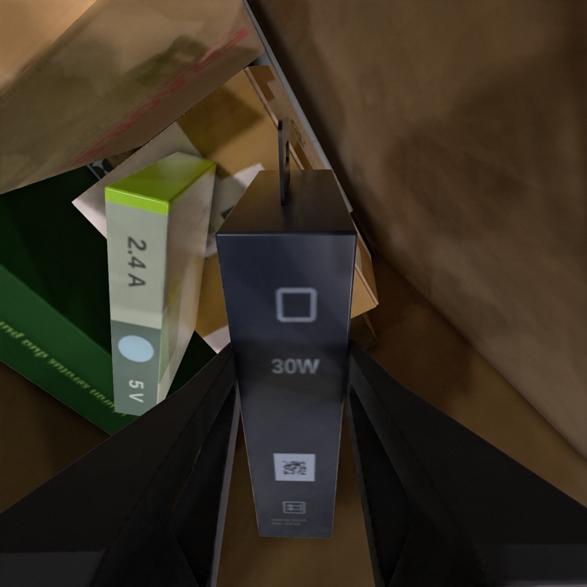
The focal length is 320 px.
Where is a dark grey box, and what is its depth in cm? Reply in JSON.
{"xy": [303, 313], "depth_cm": 9.2}
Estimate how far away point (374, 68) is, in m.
0.14
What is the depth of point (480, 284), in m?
0.16
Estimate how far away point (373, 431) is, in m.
0.10
